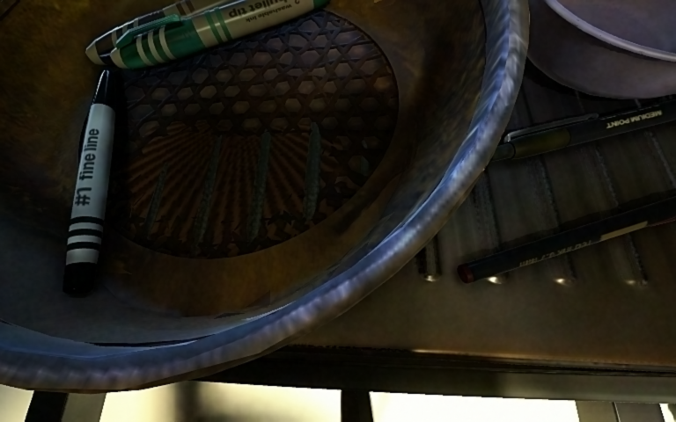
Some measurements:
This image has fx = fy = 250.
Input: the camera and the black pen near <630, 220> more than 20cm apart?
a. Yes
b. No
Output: b. No
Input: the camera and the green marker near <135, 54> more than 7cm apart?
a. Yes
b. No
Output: a. Yes
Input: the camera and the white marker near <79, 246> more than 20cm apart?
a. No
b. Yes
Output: a. No
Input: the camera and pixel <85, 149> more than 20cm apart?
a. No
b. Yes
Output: a. No
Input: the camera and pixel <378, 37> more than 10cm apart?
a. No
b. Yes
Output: b. Yes
